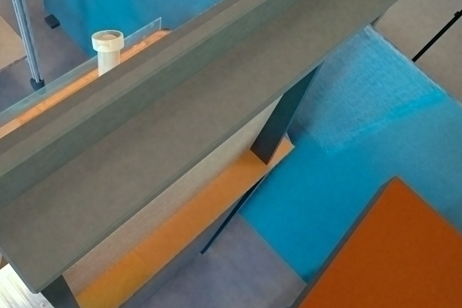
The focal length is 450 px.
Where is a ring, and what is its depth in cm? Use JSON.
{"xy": [118, 40], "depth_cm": 56.0}
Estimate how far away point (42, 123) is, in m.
0.238
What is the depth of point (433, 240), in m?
0.453
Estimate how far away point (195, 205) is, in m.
0.618
